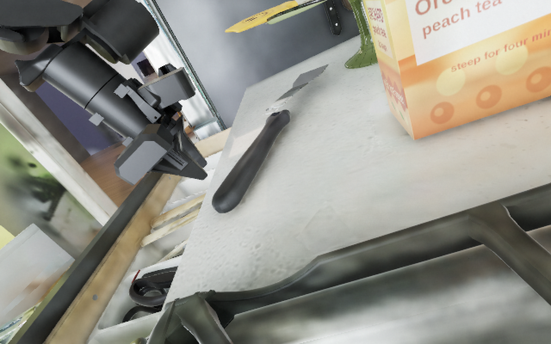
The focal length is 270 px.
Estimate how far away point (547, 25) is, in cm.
16.6
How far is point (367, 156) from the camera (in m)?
0.22
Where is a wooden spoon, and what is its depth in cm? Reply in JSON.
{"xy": [161, 233], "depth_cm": 49.6}
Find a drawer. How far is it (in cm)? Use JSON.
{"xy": [135, 216], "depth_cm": 52.0}
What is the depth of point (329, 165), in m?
0.24
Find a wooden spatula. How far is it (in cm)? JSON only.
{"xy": [162, 218], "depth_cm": 54.4}
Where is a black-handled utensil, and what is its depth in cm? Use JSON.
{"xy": [242, 172], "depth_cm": 25.7}
